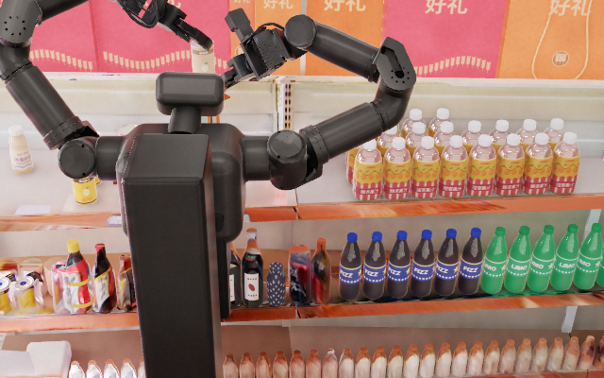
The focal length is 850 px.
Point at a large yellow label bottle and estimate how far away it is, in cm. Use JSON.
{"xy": [449, 185], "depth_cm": 230.5}
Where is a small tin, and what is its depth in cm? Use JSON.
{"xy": [26, 291], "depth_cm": 239.0}
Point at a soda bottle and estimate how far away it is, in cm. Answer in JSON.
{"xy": [396, 290], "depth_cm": 249.5}
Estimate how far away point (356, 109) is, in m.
1.885
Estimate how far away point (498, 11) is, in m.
2.365
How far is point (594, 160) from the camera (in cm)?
251.9
